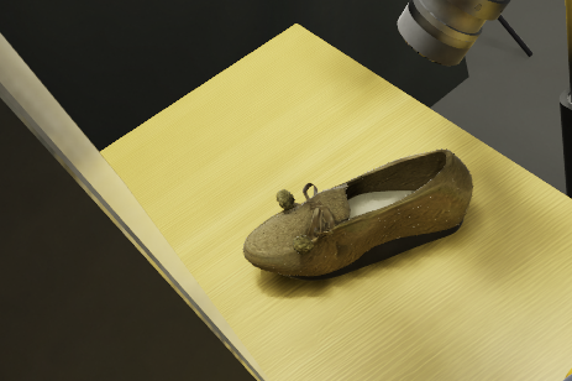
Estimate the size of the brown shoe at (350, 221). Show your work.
Actual span ≈ 23.9 cm
Edge pixels: (242, 251), (473, 188)
Apparent span = √((473 − 242)² + (251 − 188)²) = 239 px
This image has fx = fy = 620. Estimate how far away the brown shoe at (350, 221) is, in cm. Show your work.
Distance = focal length × actual span ÷ apparent span = 620 × 23.9 ÷ 239 = 62.0 cm
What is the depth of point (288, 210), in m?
0.65
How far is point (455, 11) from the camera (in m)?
0.42
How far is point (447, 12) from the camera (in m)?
0.42
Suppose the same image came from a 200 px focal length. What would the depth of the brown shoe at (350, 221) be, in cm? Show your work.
Distance = focal length × actual span ÷ apparent span = 200 × 23.9 ÷ 239 = 20.0 cm
